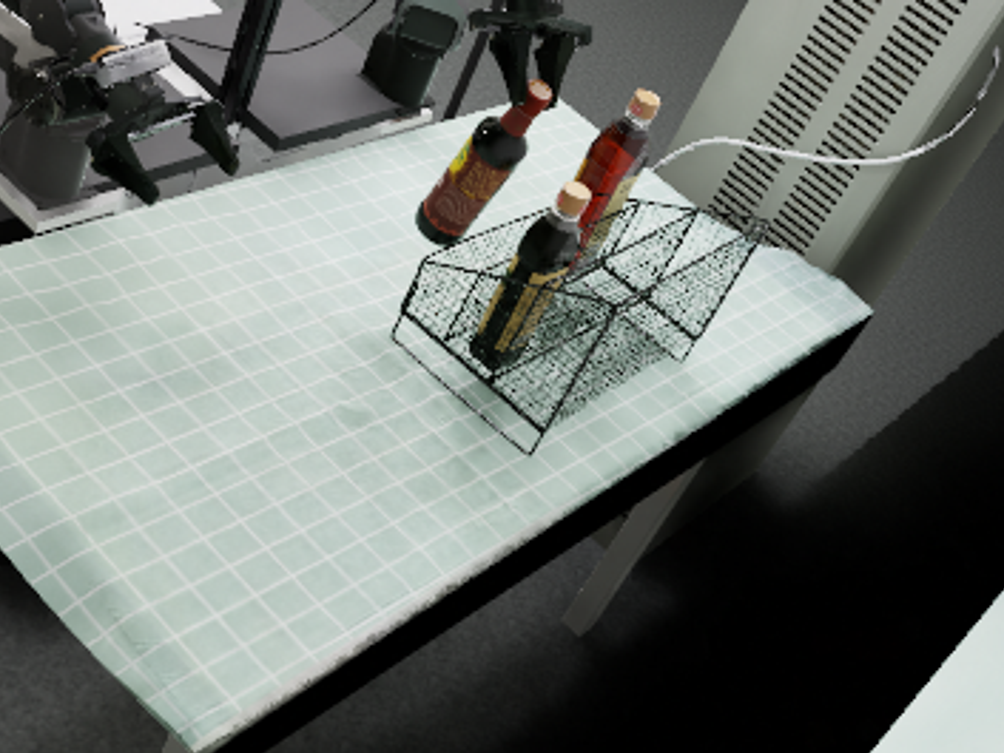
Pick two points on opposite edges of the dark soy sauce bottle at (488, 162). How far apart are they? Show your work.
Physical size ~ 6.1 cm
Opposite edges: (464, 144), (509, 178)
Size in the image = sqrt((509 - 464)**2 + (178 - 144)**2) = 56 px
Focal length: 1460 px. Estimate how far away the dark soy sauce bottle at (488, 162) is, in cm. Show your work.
Depth = focal length * physical size / size in the image = 1460 * 6.1 / 56 = 159.0 cm
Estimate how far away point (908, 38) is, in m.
2.104
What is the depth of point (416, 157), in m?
2.038
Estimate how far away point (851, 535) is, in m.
3.087
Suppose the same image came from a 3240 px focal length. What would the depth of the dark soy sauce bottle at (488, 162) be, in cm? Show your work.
Depth = focal length * physical size / size in the image = 3240 * 6.1 / 56 = 352.9 cm
